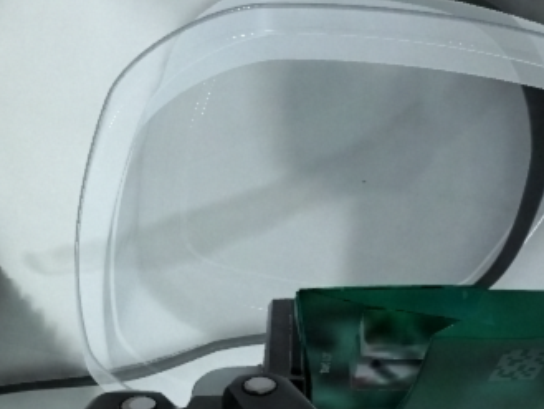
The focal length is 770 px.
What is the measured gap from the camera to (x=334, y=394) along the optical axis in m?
0.18

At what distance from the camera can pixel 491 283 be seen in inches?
10.89

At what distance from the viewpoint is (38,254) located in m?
0.28

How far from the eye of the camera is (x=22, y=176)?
0.835 ft

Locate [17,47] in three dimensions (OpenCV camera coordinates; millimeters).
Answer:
(-72, -44, 219)

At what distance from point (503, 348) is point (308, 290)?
0.04 meters

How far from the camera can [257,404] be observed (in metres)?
0.11

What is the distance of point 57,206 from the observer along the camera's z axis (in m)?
0.26

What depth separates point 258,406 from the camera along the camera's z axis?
11.3cm

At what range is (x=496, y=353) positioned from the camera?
0.14 metres

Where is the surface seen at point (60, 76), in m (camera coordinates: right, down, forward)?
(-0.062, -0.037, 0.227)

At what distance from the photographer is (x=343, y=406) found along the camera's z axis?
192 millimetres

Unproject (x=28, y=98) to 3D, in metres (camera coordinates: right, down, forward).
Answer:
(-0.073, -0.032, 0.232)
